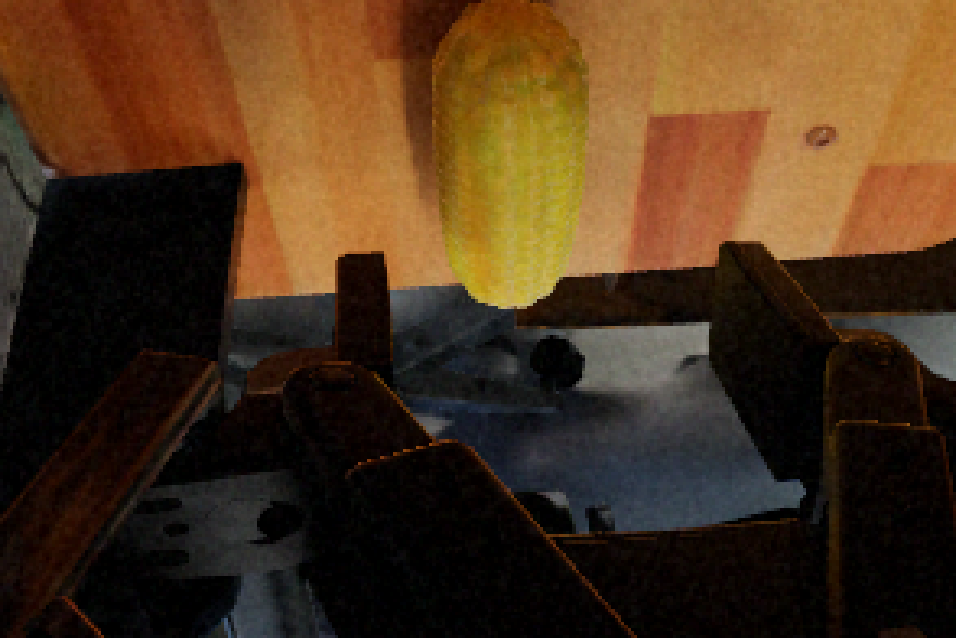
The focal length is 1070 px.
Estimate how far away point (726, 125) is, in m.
0.24
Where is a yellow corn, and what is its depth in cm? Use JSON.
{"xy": [492, 89], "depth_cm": 18.8}
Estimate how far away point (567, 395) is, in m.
1.65
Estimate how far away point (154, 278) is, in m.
0.23
